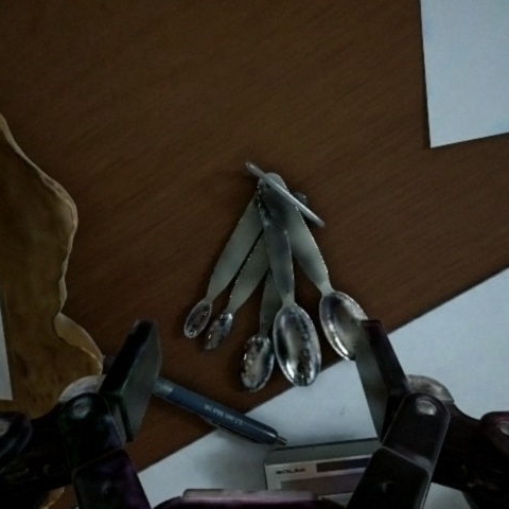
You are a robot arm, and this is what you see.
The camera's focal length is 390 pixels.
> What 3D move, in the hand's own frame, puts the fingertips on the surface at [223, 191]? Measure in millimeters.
left: 20; up: 32; forward: 77
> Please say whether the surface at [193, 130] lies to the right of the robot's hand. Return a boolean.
false
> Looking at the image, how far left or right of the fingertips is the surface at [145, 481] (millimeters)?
left: 79
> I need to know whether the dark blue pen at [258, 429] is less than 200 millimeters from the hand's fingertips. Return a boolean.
true
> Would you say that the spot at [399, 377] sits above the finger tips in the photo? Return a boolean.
false
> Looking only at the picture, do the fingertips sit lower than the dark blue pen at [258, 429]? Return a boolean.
false
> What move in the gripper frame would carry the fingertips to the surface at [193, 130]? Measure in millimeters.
left: 34; up: 63; forward: 81
